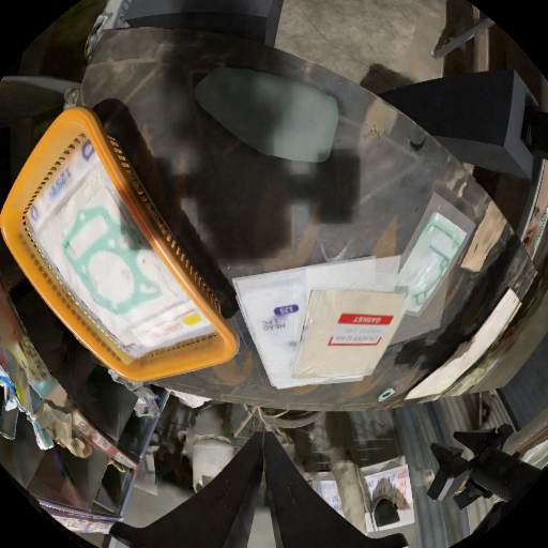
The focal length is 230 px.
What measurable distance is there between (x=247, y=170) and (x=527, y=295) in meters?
0.69

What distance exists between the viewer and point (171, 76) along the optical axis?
13.1 cm

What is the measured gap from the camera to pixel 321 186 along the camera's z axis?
0.20 meters

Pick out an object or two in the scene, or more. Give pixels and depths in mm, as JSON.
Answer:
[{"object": "beige plastic bag", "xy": [61, 417], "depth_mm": 168}, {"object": "white gasket packet", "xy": [276, 292], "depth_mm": 246}, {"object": "cream board", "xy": [461, 352], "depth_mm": 365}, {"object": "brown cardboard scrap", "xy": [492, 224], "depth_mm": 218}, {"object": "grey green rag", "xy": [289, 122], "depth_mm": 147}, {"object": "orange basket", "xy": [37, 170], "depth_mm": 110}]

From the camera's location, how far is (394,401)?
1.528ft

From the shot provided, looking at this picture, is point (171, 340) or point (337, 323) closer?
point (171, 340)

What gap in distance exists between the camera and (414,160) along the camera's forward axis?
0.18 metres

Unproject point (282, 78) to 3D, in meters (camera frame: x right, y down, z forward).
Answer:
(0.006, -0.156, 0.138)

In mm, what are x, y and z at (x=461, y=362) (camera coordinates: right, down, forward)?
(459, 216, 403)

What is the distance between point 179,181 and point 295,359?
0.26 m

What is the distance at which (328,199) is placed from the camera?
0.20m

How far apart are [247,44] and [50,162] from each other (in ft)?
0.64

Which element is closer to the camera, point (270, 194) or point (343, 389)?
point (270, 194)

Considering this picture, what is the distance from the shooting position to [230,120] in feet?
0.50

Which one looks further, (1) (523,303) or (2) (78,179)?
(1) (523,303)

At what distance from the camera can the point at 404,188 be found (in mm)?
198

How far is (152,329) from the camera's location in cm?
22.8

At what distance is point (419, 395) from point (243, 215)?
0.61 metres
